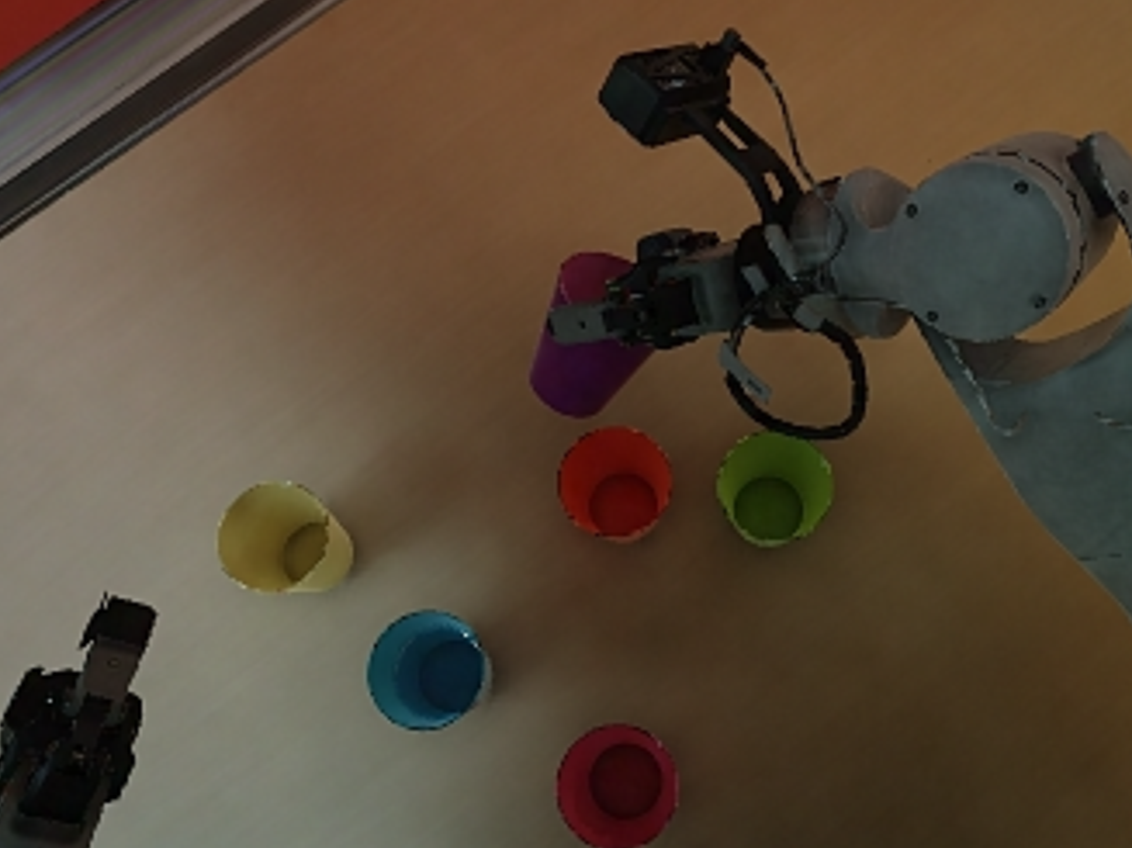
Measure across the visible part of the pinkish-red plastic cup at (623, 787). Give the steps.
True size ~ 7.7 cm
Opposite edges: (557, 787), (678, 787)
Apparent size = 678 - 557 = 121 px
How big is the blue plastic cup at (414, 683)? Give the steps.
True size ~ 7.7 cm
Opposite edges: (384, 714), (470, 628)
Apparent size = sqrt((470 - 384)**2 + (714 - 628)**2) = 122 px
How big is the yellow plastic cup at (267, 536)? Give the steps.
True size ~ 8.2 cm
Opposite edges: (218, 536), (346, 536)
Apparent size = 346 - 218 = 128 px
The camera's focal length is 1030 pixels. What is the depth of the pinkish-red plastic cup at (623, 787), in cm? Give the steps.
Distance = focal length * true size / apparent size = 1030 * 7.7 / 121 = 65.5 cm
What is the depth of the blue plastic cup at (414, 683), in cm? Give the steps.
Distance = focal length * true size / apparent size = 1030 * 7.7 / 122 = 65.0 cm
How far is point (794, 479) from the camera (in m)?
0.736
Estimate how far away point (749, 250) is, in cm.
51.3
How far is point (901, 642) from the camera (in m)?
0.723
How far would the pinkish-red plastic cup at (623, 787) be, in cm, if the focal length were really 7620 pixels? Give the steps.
Distance = focal length * true size / apparent size = 7620 * 7.7 / 121 = 484.9 cm
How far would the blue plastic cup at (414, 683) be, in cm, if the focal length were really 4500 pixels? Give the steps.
Distance = focal length * true size / apparent size = 4500 * 7.7 / 122 = 284.0 cm
